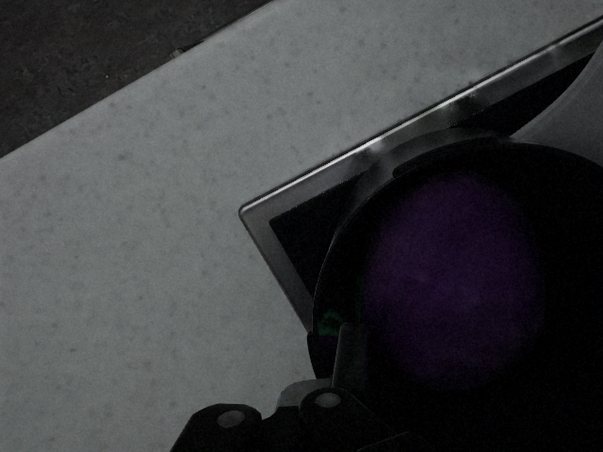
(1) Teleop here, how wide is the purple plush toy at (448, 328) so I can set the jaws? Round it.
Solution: 3 inches
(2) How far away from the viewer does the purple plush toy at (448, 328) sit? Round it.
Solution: 8 inches
